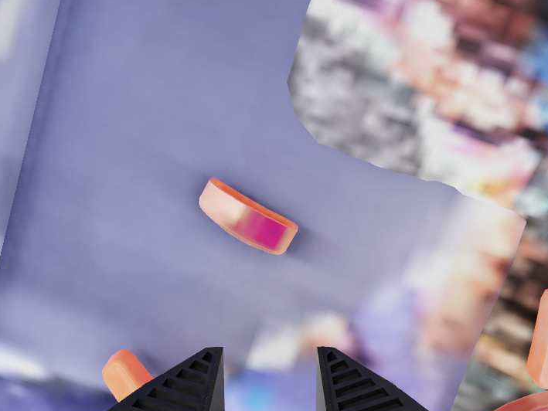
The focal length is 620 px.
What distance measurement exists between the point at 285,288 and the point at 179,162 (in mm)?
58

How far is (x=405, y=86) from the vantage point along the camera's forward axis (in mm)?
199

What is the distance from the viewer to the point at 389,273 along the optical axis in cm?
22.0

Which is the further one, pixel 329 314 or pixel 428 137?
pixel 329 314

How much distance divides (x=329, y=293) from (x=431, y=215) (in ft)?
0.15

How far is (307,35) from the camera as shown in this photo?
20.4 cm

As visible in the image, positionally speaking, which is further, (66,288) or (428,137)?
(66,288)

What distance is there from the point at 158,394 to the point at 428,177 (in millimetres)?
120

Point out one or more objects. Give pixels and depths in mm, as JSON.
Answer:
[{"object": "small curved block", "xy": [253, 222], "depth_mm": 201}]

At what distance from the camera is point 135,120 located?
214mm

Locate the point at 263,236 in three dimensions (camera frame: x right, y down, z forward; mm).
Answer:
(-3, 10, 202)

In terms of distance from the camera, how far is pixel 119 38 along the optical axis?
209mm

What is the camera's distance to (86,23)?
20.8 centimetres

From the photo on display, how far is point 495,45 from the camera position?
0.643ft

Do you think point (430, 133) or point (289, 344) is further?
point (289, 344)

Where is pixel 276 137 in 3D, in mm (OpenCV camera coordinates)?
(1, -23, 212)

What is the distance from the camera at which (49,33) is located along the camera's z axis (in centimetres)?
20.7

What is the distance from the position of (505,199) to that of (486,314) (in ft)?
0.14
